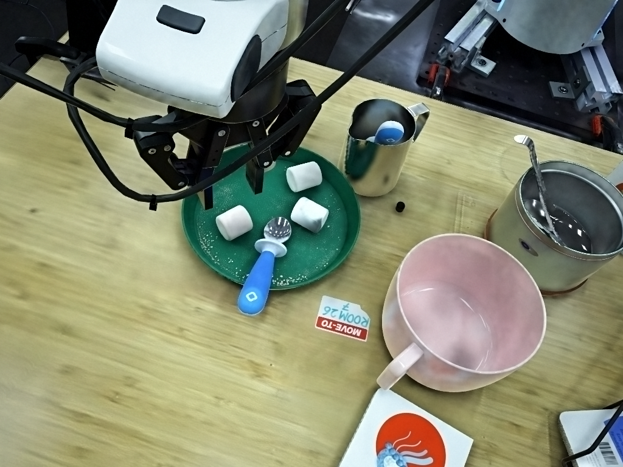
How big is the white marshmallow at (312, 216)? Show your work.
Actual size ~ 3.8 cm
Endpoints: (294, 206), (324, 223)
Apparent size = sqrt((324 - 294)**2 + (223 - 206)**2) = 34 px
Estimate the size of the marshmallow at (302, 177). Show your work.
Actual size ~ 3.9 cm
Endpoints: (287, 181), (321, 172)
Apparent size = sqrt((321 - 287)**2 + (181 - 172)**2) = 35 px
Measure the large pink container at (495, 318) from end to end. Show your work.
Actual size ~ 13.4 cm
Endpoints: (382, 310), (546, 315)
Apparent size = sqrt((546 - 382)**2 + (315 - 310)**2) = 164 px
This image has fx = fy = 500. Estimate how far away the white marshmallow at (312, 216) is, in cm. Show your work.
Depth = focal length * actual size / apparent size = 500 * 3.8 / 34 = 55.9 cm
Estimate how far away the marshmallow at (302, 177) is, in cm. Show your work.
Depth = focal length * actual size / apparent size = 500 * 3.9 / 35 = 55.7 cm
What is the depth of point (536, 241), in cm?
46.6
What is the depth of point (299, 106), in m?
0.36
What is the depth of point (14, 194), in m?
0.52
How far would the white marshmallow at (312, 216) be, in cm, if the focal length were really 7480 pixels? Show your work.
Depth = focal length * actual size / apparent size = 7480 * 3.8 / 34 = 836.0 cm
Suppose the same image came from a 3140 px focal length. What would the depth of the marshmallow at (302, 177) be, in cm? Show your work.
Depth = focal length * actual size / apparent size = 3140 * 3.9 / 35 = 349.9 cm
